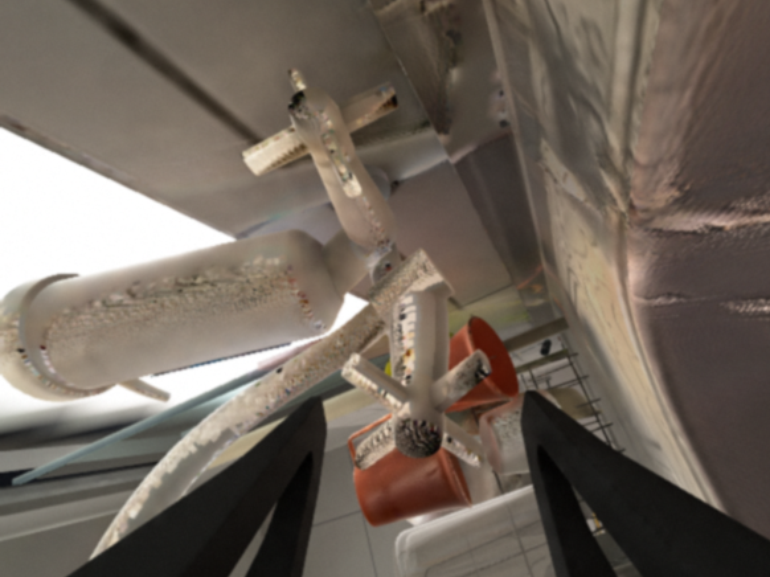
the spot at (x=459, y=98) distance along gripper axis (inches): 5
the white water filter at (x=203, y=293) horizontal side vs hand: left
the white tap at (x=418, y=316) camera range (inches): 5
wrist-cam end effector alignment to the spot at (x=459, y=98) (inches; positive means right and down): (+1, -3)
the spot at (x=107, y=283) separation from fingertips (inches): 6
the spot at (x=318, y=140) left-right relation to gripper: left
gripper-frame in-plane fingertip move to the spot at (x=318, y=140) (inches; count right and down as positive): (-1, -3)
